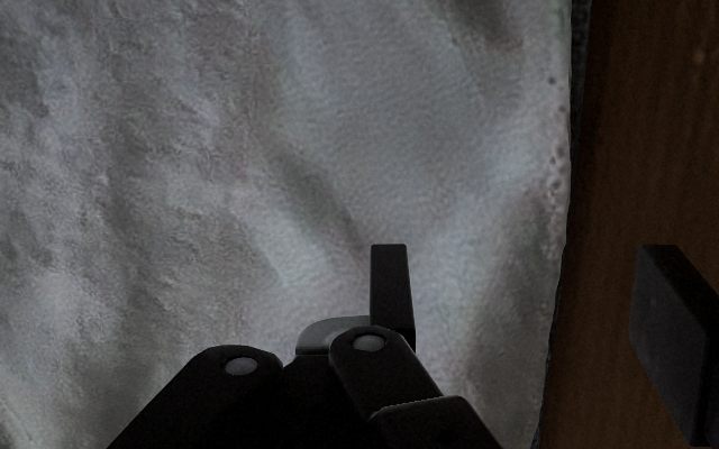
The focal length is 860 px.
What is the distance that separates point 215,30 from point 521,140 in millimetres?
70

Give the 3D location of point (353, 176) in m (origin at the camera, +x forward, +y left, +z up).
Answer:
(0.192, 0.001, 0.011)

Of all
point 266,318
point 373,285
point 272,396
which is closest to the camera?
point 272,396

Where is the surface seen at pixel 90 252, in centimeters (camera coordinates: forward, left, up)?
(20.0, 6.3, -0.6)

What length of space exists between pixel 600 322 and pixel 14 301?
0.143 metres

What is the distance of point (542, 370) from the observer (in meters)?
0.200

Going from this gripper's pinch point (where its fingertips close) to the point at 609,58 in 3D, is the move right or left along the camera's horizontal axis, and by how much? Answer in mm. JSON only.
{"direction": "right", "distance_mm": 23}

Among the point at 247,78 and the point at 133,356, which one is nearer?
the point at 247,78

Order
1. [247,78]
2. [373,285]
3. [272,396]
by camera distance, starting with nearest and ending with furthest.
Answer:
1. [272,396]
2. [373,285]
3. [247,78]

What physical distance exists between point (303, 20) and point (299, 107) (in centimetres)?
1.9

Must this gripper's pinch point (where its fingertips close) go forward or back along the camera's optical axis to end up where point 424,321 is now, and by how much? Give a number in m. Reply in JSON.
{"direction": "forward", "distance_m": 0.022}

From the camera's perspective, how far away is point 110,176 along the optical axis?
193mm

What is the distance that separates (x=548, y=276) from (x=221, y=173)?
3.01 inches

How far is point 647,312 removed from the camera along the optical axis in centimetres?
16.0

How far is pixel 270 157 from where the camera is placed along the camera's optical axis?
191mm

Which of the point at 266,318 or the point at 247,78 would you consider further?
the point at 266,318

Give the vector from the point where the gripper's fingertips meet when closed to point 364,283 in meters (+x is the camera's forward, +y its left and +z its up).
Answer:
(0.026, 0.031, -0.001)

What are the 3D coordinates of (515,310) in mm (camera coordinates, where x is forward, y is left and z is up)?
(190, -35, -19)

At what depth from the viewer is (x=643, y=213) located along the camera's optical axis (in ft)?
0.656

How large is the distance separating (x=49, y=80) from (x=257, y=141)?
47 mm

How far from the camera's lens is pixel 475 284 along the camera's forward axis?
7.45 inches

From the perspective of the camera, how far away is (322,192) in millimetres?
193

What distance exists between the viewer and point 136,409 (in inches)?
8.54

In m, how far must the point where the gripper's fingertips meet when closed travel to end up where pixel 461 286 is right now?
0.020

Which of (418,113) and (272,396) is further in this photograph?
(418,113)

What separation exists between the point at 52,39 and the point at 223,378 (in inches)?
4.05

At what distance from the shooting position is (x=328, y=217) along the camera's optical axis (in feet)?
0.640
